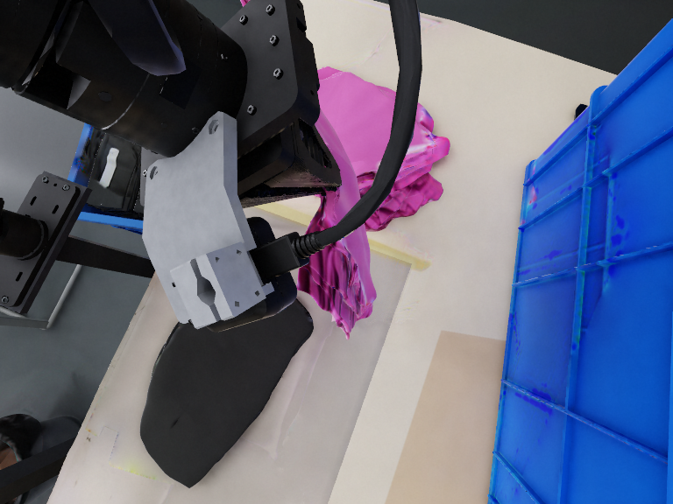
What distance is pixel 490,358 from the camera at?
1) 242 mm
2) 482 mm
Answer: 2
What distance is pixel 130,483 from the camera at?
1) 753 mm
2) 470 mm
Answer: 2
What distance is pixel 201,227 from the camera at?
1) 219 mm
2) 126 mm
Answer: 2
